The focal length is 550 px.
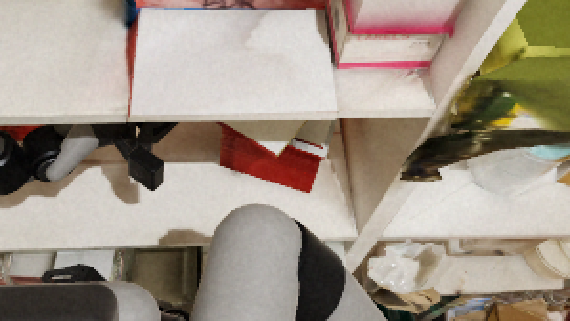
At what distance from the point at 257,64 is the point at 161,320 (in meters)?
0.286

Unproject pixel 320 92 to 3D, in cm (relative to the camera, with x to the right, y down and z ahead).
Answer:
(3.6, -7.2, 57.3)

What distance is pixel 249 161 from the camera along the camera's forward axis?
3.026 feet

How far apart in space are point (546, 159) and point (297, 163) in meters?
0.376

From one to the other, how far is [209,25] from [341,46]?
0.488ft

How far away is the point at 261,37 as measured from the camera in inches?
23.59

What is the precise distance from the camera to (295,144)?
826 millimetres

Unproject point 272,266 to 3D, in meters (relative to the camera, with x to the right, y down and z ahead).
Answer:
(-0.011, 0.083, 0.438)

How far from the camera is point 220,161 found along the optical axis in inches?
37.45

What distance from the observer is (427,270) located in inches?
43.05

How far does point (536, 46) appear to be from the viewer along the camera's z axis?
21.68 inches

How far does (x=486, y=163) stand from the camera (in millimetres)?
964

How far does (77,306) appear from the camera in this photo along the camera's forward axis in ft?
0.817

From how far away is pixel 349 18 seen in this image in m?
0.542

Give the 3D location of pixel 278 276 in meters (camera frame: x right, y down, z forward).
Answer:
(-0.006, 0.090, 0.438)

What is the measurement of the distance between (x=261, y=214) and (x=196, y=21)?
0.255 meters
